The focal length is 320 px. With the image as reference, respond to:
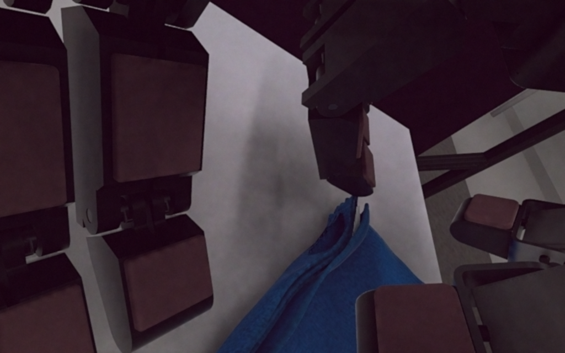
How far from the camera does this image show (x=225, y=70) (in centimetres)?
26.0

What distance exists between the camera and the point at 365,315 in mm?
88

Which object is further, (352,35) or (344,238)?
(344,238)

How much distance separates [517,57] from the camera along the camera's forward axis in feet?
0.34

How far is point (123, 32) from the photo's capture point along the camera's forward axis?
72mm

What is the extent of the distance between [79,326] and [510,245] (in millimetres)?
172

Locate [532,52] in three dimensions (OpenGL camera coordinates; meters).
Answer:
(0.075, 0.037, -0.097)

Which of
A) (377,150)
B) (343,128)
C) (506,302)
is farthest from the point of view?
(377,150)

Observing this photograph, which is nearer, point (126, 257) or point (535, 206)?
point (126, 257)

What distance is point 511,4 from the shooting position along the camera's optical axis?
8.6cm

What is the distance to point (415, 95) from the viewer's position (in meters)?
1.41

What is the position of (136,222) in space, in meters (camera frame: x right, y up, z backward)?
(-0.041, -0.013, -0.090)

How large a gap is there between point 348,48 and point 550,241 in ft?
0.41

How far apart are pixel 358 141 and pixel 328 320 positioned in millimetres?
102

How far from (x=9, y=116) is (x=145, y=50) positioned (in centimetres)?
3.0

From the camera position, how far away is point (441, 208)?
1.64 m

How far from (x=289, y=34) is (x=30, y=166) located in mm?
1294

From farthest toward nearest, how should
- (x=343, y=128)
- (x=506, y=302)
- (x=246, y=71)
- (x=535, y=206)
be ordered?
(x=246, y=71) → (x=535, y=206) → (x=343, y=128) → (x=506, y=302)

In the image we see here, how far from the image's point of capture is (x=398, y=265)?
22.6 centimetres

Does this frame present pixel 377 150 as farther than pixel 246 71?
Yes

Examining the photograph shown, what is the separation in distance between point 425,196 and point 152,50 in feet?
5.00

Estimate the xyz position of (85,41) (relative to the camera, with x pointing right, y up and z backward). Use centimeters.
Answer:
(-4.3, 3.0, -7.1)

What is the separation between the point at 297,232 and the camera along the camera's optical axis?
0.723ft
